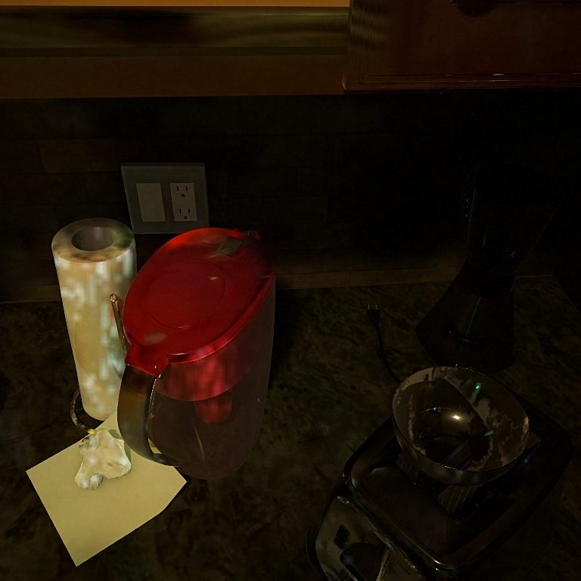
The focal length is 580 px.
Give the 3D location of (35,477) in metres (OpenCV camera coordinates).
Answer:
(-0.314, 0.231, 0.713)

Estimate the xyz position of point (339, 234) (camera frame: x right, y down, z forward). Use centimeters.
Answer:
(7.9, -9.1, 93.2)

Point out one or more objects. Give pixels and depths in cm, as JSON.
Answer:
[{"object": "metal bowl", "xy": [488, 406], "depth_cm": 55.9}, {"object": "water filter pitcher", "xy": [197, 430], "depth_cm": 62.2}, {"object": "crumpled tissue", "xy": [100, 445], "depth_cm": 70.1}, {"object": "blender jug", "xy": [501, 222], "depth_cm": 71.3}]

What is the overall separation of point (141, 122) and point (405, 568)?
0.614 meters

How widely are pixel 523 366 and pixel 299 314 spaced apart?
0.354m

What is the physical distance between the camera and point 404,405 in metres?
0.558

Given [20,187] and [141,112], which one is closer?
[141,112]

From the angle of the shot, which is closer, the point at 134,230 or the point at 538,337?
the point at 134,230

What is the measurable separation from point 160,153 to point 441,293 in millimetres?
524

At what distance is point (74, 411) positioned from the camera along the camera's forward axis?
0.780 m

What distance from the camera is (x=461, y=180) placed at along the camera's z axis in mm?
891

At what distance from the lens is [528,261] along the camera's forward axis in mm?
1019

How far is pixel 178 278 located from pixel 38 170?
34.4 centimetres

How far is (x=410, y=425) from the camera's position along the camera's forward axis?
22.10 inches

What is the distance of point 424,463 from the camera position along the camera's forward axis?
0.487 metres

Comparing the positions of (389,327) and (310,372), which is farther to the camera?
(389,327)

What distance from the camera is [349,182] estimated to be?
87.0 cm

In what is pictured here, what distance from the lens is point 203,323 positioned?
0.562 meters
